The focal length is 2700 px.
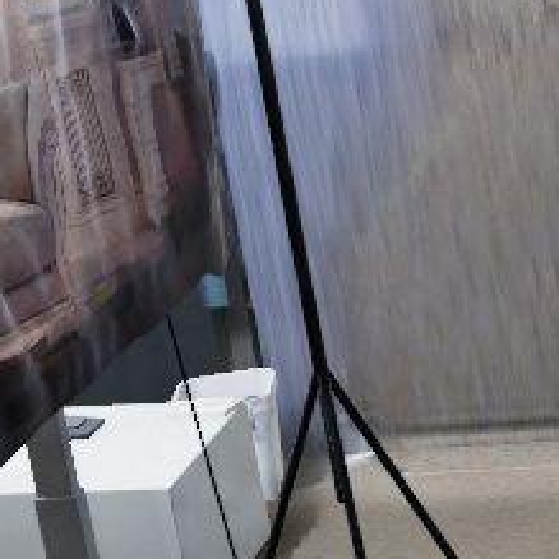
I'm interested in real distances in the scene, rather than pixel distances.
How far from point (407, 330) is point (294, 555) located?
631 millimetres

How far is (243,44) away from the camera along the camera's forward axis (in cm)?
554.6

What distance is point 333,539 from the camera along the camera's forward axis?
5266 millimetres

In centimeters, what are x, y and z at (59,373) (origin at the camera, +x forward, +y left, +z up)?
(378.1, 30.7, -13.2)

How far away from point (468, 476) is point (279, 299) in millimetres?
565

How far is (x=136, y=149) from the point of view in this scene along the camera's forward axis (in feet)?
13.605

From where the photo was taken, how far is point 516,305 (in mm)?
5529

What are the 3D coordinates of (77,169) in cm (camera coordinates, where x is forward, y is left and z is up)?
(392.3, 29.2, 15.9)

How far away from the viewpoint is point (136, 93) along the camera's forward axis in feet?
13.676

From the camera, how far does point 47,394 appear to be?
147.08 inches

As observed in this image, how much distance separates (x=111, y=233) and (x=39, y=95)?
284 mm

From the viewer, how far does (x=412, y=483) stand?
5.497 metres

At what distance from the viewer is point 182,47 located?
14.383 feet

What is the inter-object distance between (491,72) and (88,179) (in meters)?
1.623

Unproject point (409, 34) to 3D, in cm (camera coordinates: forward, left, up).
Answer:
(542.9, -26.1, 49.1)

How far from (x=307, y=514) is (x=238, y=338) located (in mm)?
482

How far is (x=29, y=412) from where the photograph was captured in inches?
143.92
